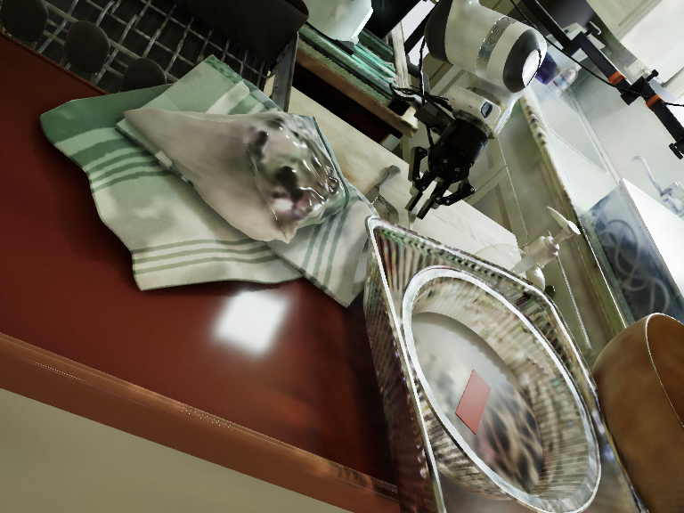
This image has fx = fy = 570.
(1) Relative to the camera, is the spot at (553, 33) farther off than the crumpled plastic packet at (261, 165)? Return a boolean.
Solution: true
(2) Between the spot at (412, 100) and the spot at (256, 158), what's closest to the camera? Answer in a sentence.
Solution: The spot at (256, 158) is closer.
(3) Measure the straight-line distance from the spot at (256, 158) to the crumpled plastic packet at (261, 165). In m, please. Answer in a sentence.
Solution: The distance is about 0.008 m.
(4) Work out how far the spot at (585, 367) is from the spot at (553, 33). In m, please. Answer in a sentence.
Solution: That's roughly 1.070 m.
